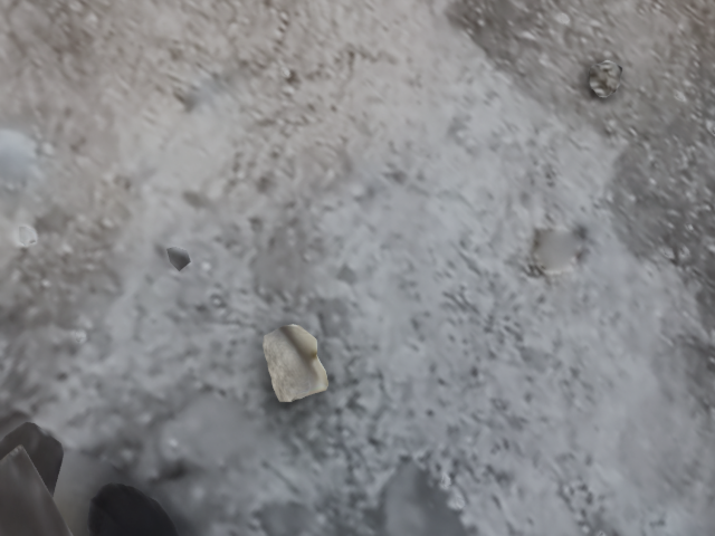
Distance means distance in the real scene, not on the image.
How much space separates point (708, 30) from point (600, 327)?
0.290m

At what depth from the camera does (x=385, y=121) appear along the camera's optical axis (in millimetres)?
428

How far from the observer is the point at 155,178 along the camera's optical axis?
38.5 centimetres

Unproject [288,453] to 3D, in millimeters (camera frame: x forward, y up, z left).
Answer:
(343, -103, 38)

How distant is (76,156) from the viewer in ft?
1.252

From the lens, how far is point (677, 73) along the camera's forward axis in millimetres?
488

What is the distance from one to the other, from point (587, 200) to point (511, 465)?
0.627 feet

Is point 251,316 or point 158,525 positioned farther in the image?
point 251,316

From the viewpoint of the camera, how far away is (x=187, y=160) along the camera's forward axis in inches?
15.48

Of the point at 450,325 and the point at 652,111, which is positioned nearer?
the point at 450,325

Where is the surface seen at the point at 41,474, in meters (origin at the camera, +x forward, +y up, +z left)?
(0.310, -0.103, 0.158)

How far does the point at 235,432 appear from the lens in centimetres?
34.2

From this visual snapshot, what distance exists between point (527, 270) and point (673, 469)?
14.8cm

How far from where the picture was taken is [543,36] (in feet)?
1.570

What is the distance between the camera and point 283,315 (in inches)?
14.52

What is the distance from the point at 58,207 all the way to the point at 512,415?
0.298 m

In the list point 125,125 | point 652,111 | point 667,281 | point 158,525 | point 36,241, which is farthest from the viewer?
point 652,111
